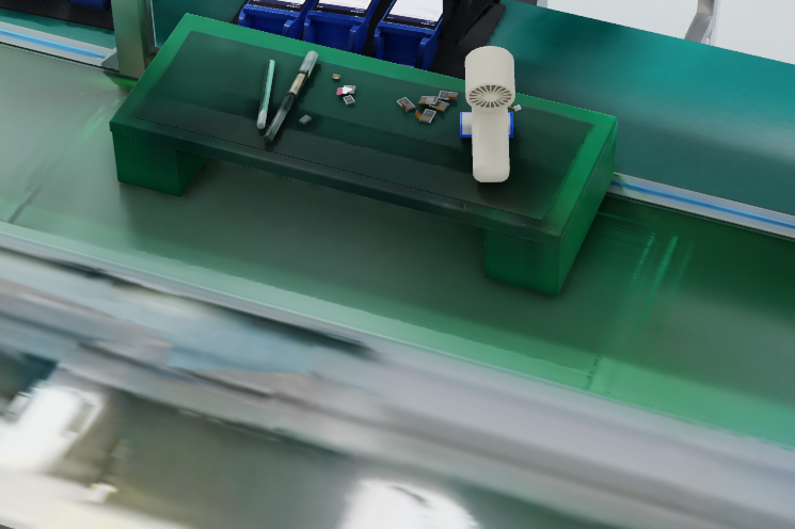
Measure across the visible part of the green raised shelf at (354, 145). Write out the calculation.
True size ≈ 62.4 cm
Edges: (133, 87), (597, 209)
Apparent size = √((597 - 133)² + (209 - 87)²) = 480 px
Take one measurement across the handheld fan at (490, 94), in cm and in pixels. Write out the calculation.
True size ≈ 16.9 cm
Edges: (490, 46), (490, 182)
Apparent size = 182 - 46 = 136 px
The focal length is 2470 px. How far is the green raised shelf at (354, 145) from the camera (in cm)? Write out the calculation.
Distance from the camera = focal length × true size / apparent size = 2470 × 62.4 / 480 = 321.1 cm
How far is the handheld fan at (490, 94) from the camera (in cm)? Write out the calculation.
Distance from the camera = focal length × true size / apparent size = 2470 × 16.9 / 136 = 306.9 cm
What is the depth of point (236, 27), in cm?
329.8
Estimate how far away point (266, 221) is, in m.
3.173
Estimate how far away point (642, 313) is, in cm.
304.3
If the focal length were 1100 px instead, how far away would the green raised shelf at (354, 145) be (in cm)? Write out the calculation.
Distance from the camera = focal length × true size / apparent size = 1100 × 62.4 / 480 = 143.0 cm
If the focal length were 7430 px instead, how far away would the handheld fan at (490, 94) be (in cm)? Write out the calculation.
Distance from the camera = focal length × true size / apparent size = 7430 × 16.9 / 136 = 923.3 cm
